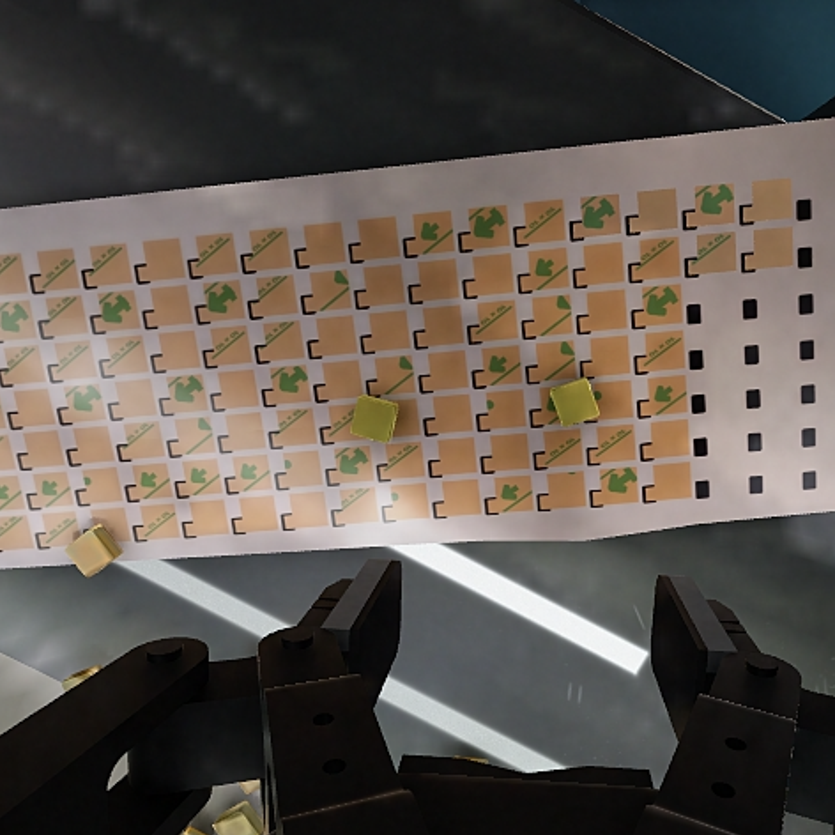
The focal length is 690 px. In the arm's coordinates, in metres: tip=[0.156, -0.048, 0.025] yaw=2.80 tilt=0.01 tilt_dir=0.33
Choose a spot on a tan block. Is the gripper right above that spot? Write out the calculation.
Tan block: at (237, 832)
Spot straight below the gripper: (529, 542)
Error right in the image ≈ -0.085 m
Error up in the image ≈ -0.095 m
Image right, in the arm's axes = (cos(yaw), sin(yaw)) = (cos(2.80), sin(2.80)) = (-0.942, 0.335)
Image up, in the arm's axes = (-sin(yaw), cos(yaw)) = (-0.335, -0.942)
Move = error right × image right + error up × image up = -0.085 × (-0.942, 0.335) + (-0.095) × (-0.335, -0.942) = (0.112, 0.061) m
New position = tip + move = (0.156, -0.048) + (0.112, 0.061) = (0.268, 0.013) m
Distance to move = √(0.112² + 0.061²) = 0.128 m
Lined up (within 0.02 m)? 0.128 ≥ 0.02, so no
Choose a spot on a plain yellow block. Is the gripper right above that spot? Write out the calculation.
Plain yellow block: at (568, 395)
Spot straight below the gripper: (529, 542)
Error right in the image ≈ 0.009 m
Error up in the image ≈ 0.044 m
Image right, in the arm's axes = (cos(yaw), sin(yaw)) = (cos(2.80), sin(2.80)) = (-0.942, 0.335)
Image up, in the arm's axes = (-sin(yaw), cos(yaw)) = (-0.335, -0.942)
Move = error right × image right + error up × image up = 0.009 × (-0.942, 0.335) + 0.044 × (-0.335, -0.942) = (-0.023, -0.038) m
New position = tip + move = (0.156, -0.048) + (-0.023, -0.038) = (0.133, -0.086) m
Distance to move = √((-0.023)² + (-0.038)²) = 0.044 m
Lined up (within 0.02 m)? 0.044 ≥ 0.02, so no
